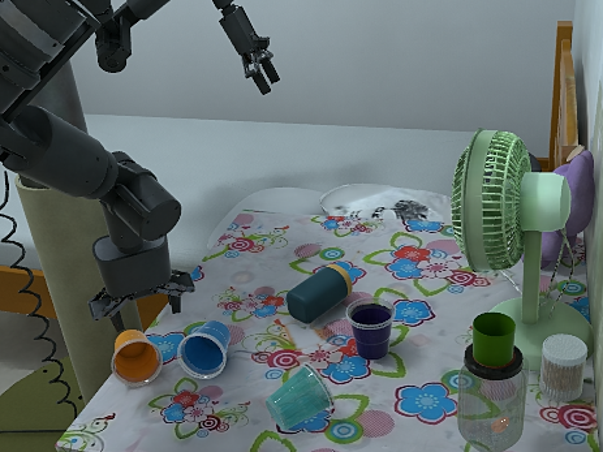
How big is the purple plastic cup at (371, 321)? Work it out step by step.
True size ~ 10.1 cm
Opposite edges: (371, 296), (371, 360)
Size in the image = 360 - 296 = 64 px
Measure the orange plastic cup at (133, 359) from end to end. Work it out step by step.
True size ~ 8.9 cm
Opposite edges: (114, 342), (154, 379)
Size in the image = sqrt((154 - 114)**2 + (379 - 342)**2) = 54 px
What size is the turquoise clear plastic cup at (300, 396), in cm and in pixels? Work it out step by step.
True size ~ 9.6 cm
Opposite edges: (272, 416), (325, 380)
Size in the image = sqrt((325 - 272)**2 + (416 - 380)**2) = 64 px
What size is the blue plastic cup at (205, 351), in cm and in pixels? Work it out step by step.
True size ~ 9.6 cm
Opposite edges: (186, 371), (228, 329)
Size in the image = sqrt((228 - 186)**2 + (371 - 329)**2) = 59 px
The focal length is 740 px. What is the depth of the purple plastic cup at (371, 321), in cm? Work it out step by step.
Depth = focal length * true size / size in the image = 740 * 10.1 / 64 = 116.8 cm
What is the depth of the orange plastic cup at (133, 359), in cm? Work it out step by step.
Depth = focal length * true size / size in the image = 740 * 8.9 / 54 = 122.0 cm
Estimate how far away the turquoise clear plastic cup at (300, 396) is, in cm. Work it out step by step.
Depth = focal length * true size / size in the image = 740 * 9.6 / 64 = 111.0 cm
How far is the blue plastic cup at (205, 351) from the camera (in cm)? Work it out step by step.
Depth = focal length * true size / size in the image = 740 * 9.6 / 59 = 120.4 cm
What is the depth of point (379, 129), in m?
2.566
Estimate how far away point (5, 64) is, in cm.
57.8
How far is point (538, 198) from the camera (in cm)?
107.1
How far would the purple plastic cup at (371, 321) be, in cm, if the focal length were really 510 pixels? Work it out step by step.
Depth = focal length * true size / size in the image = 510 * 10.1 / 64 = 80.5 cm
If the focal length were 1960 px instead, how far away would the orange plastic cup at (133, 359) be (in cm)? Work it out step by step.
Depth = focal length * true size / size in the image = 1960 * 8.9 / 54 = 323.0 cm
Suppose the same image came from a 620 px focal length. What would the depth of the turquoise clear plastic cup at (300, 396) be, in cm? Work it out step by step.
Depth = focal length * true size / size in the image = 620 * 9.6 / 64 = 93.0 cm
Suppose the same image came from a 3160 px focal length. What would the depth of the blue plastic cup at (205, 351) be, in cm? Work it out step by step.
Depth = focal length * true size / size in the image = 3160 * 9.6 / 59 = 514.2 cm
